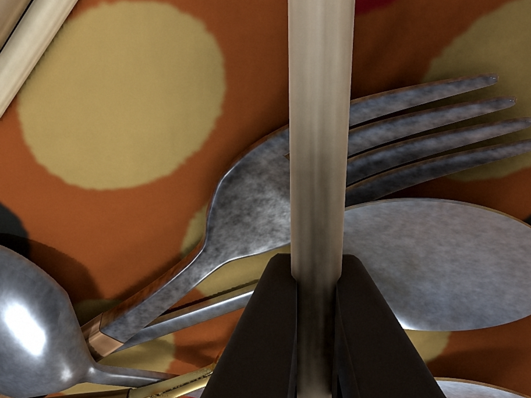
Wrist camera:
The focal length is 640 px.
Which is closer, the fork seen at (254, 190) or the pale chopstick seen at (51, 3), to the gripper fingertips?
Pretty sure it's the fork.

